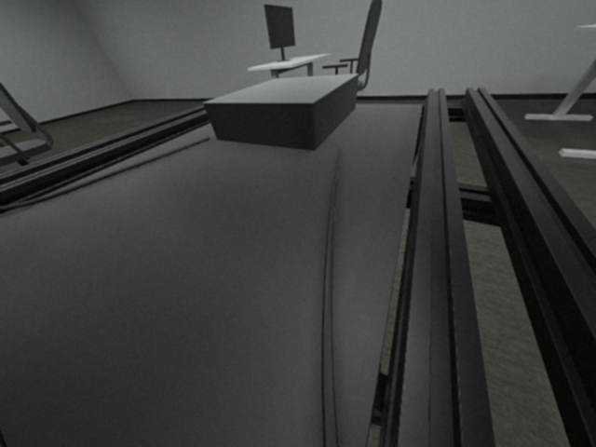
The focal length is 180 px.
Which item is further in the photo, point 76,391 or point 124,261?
point 124,261

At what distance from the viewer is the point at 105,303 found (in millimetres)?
144

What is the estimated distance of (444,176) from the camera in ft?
0.586

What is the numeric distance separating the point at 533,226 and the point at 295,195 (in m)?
0.197

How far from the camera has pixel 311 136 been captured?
0.950 ft

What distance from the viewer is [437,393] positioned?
77mm

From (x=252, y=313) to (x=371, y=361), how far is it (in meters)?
0.078

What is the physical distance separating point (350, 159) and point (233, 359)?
26.7 centimetres

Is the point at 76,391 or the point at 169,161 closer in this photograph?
the point at 76,391

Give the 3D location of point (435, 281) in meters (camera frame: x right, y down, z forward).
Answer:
(0.083, 0.035, 0.111)

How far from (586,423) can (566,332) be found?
0.039 metres

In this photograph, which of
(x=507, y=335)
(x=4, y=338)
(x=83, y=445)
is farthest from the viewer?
(x=507, y=335)

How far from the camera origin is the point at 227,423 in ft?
0.296

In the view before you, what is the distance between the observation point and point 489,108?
0.311 metres

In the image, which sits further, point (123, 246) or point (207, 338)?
point (123, 246)

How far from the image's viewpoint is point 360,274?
14.0cm

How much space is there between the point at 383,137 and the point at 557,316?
29.5 centimetres

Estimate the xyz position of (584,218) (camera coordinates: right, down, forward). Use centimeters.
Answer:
(19.9, -0.4, 12.7)

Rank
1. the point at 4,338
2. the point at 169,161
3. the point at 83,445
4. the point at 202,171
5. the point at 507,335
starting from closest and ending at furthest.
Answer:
the point at 83,445 → the point at 4,338 → the point at 202,171 → the point at 169,161 → the point at 507,335

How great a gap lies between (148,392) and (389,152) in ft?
1.139

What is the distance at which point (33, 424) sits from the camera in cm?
9.7

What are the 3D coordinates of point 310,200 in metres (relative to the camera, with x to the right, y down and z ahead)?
(0.015, -0.026, 0.211)

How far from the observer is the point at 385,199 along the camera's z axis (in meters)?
0.199
